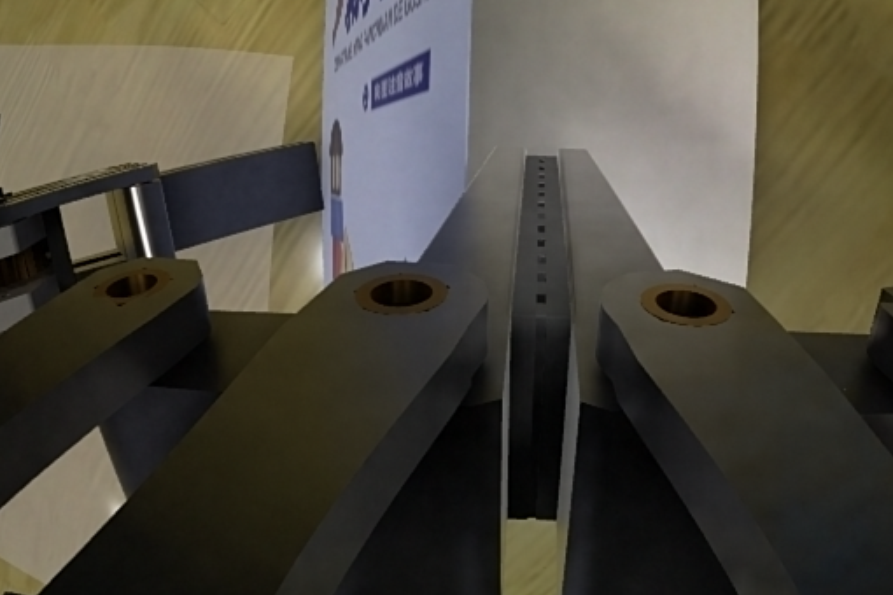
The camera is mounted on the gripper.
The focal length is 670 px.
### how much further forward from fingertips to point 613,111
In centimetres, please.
Point 613,111: 11.6cm.

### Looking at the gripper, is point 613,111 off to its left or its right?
Right, that's it.

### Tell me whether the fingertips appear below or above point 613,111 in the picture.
The fingertips appear below point 613,111 in the picture.

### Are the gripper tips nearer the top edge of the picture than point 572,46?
No.

